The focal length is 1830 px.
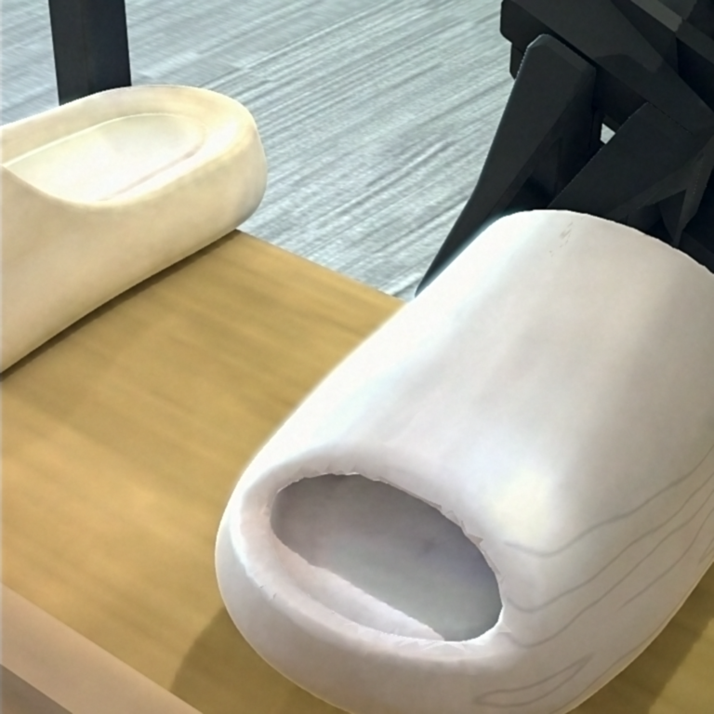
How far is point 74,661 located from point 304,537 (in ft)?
0.30

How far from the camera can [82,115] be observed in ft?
2.25

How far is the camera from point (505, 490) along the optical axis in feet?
1.32

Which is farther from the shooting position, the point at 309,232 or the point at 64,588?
the point at 309,232

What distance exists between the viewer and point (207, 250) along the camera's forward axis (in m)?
0.66

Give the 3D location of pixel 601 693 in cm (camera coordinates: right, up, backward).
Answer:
(6.2, -8.5, -46.4)

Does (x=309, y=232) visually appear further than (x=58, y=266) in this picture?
Yes

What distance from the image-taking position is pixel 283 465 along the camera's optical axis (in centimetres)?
43.5

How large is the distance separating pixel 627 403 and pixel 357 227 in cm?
207.5

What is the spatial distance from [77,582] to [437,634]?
0.440 feet

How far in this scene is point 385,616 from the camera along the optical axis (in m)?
0.41

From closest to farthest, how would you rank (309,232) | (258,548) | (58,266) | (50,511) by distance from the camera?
(258,548)
(50,511)
(58,266)
(309,232)

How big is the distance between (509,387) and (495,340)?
0.050 feet

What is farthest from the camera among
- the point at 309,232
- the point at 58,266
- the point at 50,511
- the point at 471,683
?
the point at 309,232

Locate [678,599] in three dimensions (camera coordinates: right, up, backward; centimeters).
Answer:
(7.6, -5.8, -43.5)

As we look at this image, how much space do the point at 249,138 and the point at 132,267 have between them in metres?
0.07

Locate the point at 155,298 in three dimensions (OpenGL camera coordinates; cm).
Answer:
(-6.9, 2.0, -63.0)

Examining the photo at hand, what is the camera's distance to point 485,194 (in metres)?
0.49

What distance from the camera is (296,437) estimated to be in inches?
17.35

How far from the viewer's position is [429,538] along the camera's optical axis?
17.54 inches

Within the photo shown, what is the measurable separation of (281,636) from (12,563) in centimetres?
13.6

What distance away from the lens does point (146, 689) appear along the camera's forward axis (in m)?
0.36

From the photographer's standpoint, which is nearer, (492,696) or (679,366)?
(492,696)
